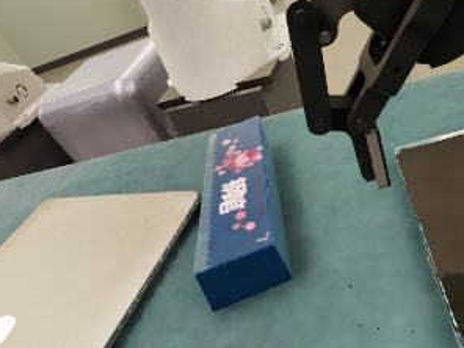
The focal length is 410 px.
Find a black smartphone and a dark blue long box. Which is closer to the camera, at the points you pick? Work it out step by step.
Black smartphone: at (455, 182), depth ≈ 25.9 cm
Dark blue long box: at (232, 195), depth ≈ 28.6 cm
Compare the depths: 25.9 < 28.6
Answer: black smartphone
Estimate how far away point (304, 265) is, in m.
0.267
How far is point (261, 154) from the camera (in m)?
0.311
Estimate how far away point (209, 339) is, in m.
0.252
